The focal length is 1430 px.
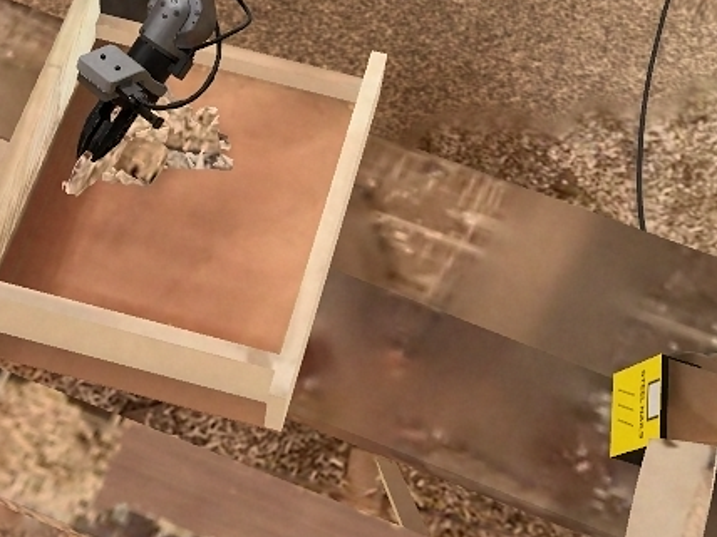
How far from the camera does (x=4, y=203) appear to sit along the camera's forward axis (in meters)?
1.475

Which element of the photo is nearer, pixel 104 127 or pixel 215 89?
pixel 104 127

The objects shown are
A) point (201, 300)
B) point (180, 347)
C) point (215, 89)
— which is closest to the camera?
point (180, 347)

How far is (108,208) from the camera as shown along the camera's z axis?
1.561 metres

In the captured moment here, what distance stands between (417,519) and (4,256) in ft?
1.876

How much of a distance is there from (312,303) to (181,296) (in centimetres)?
15.9

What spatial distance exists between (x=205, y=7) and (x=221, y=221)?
24.7 centimetres

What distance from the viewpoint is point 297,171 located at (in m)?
1.615

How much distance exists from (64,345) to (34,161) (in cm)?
22.3

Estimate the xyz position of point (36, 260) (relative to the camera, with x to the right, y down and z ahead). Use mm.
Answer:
(-345, -9, 1516)

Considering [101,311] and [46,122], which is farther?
[46,122]

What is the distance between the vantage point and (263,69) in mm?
1664

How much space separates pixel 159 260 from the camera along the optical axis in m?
1.534

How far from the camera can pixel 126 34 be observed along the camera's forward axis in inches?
65.62

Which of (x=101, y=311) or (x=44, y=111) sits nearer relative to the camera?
(x=101, y=311)

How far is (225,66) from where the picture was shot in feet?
5.493

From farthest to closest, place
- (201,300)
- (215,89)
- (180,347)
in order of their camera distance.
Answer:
(215,89) → (201,300) → (180,347)

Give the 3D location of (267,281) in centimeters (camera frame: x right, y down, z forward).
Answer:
(-9.8, 1.4, 153.4)

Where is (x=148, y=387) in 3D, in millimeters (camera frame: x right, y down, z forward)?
(-215, 122, 1452)

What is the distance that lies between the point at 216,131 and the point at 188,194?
0.085 meters

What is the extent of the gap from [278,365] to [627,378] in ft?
1.177

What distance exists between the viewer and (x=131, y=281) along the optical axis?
151.5cm

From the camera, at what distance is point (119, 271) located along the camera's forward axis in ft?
4.988
